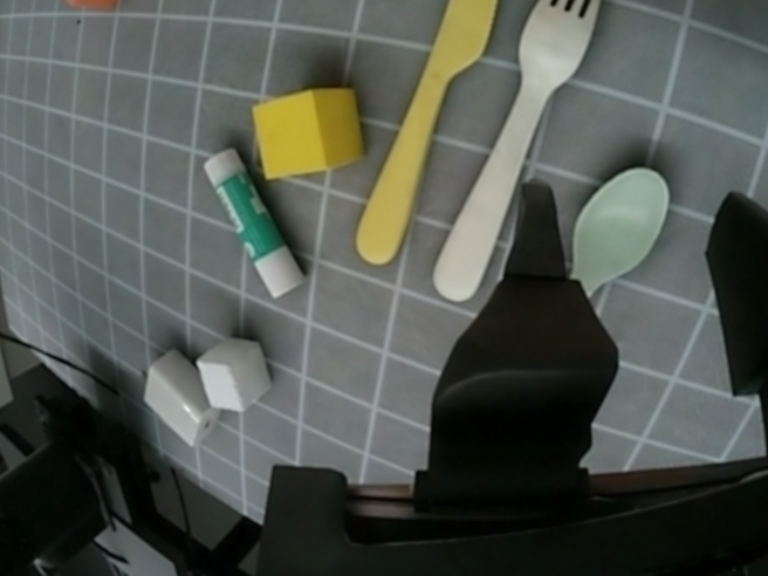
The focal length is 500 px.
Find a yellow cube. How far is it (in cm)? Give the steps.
Position in the image: (321, 131)
Opposite edges: (302, 91), (315, 170)
Apparent size = √((315 - 302)² + (170 - 91)²) = 80 px
True size ≈ 3.4 cm
Distance from the camera = focal length × true size / apparent size = 500 × 3.4 / 80 = 21.2 cm
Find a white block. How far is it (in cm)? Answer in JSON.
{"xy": [193, 413], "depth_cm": 28.4}
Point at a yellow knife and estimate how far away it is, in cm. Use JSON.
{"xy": [393, 183], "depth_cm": 22.1}
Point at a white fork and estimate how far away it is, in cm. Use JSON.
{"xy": [554, 50], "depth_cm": 18.0}
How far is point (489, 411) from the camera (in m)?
0.060
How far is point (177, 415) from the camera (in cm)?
29.2
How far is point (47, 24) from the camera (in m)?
0.282
